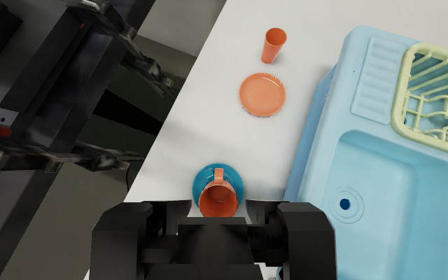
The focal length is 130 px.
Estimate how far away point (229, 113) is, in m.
0.28
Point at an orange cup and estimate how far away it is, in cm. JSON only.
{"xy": [218, 200], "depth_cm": 23.0}
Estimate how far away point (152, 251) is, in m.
0.10
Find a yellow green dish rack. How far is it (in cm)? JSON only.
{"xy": [399, 99], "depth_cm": 16.8}
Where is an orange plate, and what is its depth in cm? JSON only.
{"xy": [262, 94], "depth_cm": 28.3}
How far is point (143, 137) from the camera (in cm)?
74.7
